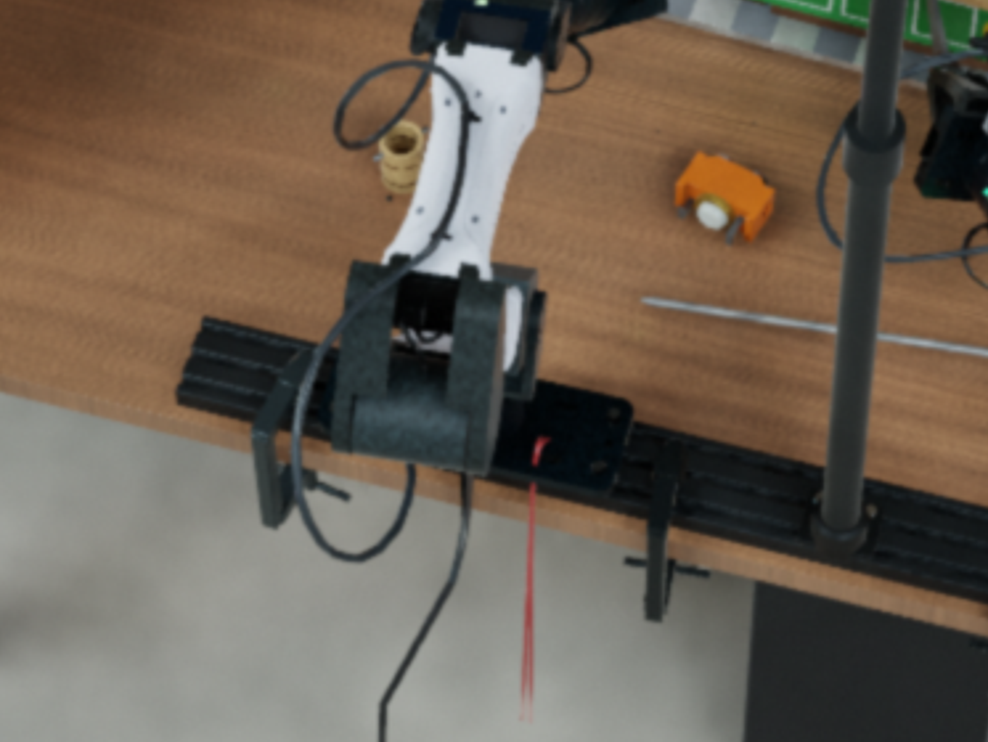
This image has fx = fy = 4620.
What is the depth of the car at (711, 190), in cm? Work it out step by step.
True size ≈ 6.5 cm
Edge pixels: (682, 174), (765, 220)
Apparent size = sqrt((765 - 682)^2 + (220 - 174)^2) = 95 px
Distance = focal length * true size / apparent size = 4620 * 6.5 / 95 = 316.1 cm
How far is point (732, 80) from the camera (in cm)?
322.6
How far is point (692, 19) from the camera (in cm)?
324.1
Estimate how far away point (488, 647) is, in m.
3.777
